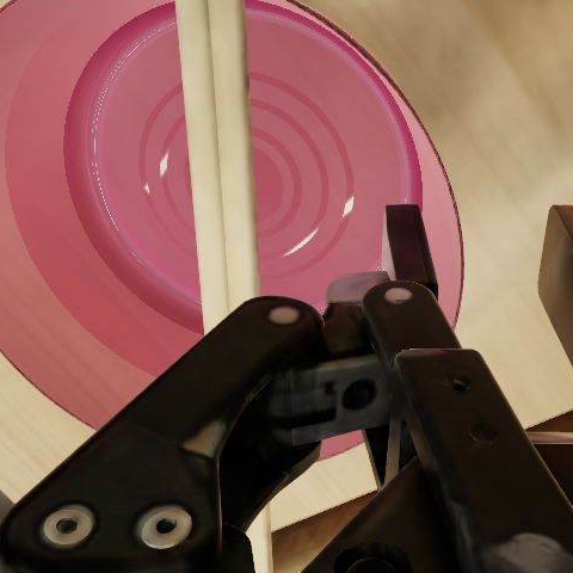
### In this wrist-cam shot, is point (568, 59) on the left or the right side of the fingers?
right

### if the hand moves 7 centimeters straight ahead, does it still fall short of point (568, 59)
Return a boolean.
false

